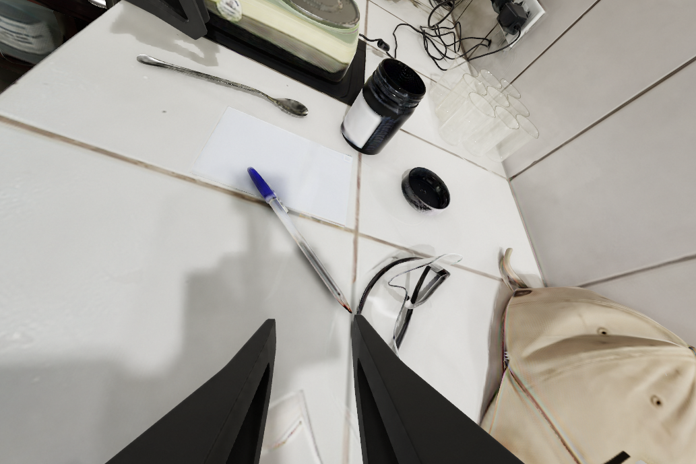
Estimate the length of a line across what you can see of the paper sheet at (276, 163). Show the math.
Physical span ~ 14.8 cm
Endpoints: (208, 139), (348, 188)
Span in pixels = sqrt((348 - 208)**2 + (188 - 139)**2) = 148 px
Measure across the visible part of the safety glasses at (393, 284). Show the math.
Physical span ~ 5.0 cm
Endpoints: (376, 274), (423, 303)
Span in pixels = sqrt((423 - 376)**2 + (303 - 274)**2) = 55 px
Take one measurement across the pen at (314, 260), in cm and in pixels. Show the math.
Physical span ~ 12.1 cm
Endpoints: (271, 199), (351, 313)
Span in pixels = sqrt((351 - 271)**2 + (313 - 199)**2) = 139 px
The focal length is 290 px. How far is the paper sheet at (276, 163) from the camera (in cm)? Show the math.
Distance = focal length * physical span / span in pixels = 290 * 14.8 / 148 = 29.0 cm
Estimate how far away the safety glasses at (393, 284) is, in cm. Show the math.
Distance = focal length * physical span / span in pixels = 290 * 5.0 / 55 = 26.4 cm
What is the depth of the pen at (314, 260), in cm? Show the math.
Distance = focal length * physical span / span in pixels = 290 * 12.1 / 139 = 25.2 cm
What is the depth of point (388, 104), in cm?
30.1
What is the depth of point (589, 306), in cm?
25.8
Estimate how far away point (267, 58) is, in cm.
37.6
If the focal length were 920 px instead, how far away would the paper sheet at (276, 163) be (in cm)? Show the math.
Distance = focal length * physical span / span in pixels = 920 * 14.8 / 148 = 92.0 cm
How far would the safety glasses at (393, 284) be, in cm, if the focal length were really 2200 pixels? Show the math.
Distance = focal length * physical span / span in pixels = 2200 * 5.0 / 55 = 200.0 cm
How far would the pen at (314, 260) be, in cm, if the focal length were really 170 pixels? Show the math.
Distance = focal length * physical span / span in pixels = 170 * 12.1 / 139 = 14.8 cm
